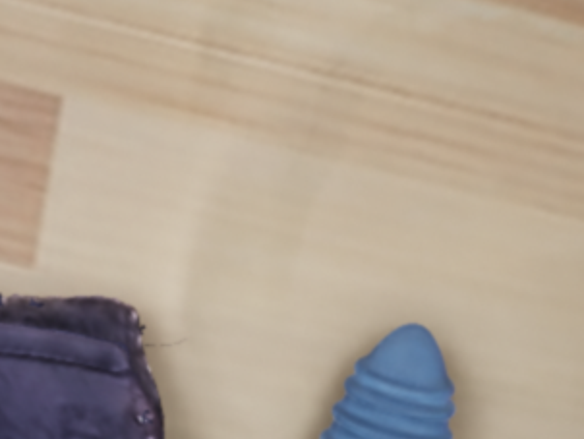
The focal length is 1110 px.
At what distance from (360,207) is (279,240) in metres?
0.01

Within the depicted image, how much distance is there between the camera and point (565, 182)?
0.602 feet

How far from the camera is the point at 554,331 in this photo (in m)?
0.19

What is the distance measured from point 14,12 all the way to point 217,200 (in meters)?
0.04

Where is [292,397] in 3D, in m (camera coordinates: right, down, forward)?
(0.000, 0.031, 0.194)

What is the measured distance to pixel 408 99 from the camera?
180mm

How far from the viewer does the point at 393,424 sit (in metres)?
0.18

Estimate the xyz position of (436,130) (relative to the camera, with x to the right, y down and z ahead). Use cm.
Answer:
(2.3, -1.4, 18.1)

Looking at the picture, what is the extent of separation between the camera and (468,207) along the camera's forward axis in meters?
0.18

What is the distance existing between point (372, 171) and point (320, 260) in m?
0.02

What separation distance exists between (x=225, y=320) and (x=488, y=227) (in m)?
0.05

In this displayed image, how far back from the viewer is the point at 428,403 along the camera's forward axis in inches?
7.19

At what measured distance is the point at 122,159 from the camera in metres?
0.18

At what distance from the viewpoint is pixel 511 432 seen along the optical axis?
0.641ft

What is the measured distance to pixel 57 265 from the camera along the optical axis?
0.615ft

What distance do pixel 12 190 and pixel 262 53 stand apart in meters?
0.05

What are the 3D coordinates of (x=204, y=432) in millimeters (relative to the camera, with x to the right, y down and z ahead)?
(-16, 38, 195)
